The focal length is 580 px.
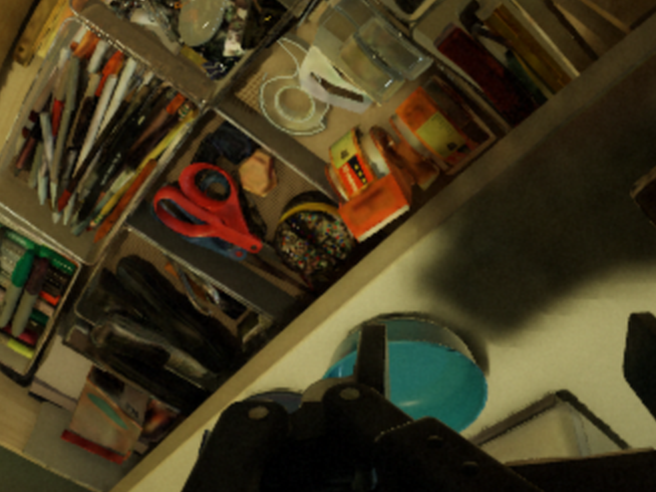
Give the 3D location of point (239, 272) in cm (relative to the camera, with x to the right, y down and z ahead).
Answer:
(-9.4, 2.7, 61.6)

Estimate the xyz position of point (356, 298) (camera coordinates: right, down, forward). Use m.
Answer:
(0.019, 0.035, 0.386)

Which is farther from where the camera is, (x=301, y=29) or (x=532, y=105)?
(x=301, y=29)

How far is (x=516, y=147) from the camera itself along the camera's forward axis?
0.327 m

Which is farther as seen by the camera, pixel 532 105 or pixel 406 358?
pixel 532 105

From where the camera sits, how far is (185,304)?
2.188 ft

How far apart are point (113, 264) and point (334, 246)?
25.9 cm

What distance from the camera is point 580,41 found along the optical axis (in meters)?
0.490

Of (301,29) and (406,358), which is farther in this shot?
(301,29)

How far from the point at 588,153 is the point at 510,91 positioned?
14.7 cm

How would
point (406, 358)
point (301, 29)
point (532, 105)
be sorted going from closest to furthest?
point (406, 358) → point (532, 105) → point (301, 29)

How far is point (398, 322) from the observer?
0.371 meters

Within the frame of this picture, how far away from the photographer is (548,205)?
13.16 inches

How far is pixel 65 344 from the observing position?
65.8 cm

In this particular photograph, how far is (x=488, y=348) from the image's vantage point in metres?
0.409

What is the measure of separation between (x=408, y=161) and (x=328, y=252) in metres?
0.128

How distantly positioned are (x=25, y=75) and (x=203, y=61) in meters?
0.191

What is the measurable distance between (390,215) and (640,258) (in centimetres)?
19.9

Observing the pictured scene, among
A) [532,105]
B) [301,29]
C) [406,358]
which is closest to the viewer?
[406,358]

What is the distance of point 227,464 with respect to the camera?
3.74 inches

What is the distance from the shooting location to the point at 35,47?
475mm

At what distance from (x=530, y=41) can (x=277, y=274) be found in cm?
35.1

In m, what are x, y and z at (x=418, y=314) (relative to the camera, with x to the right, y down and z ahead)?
(0.061, 0.046, 0.392)
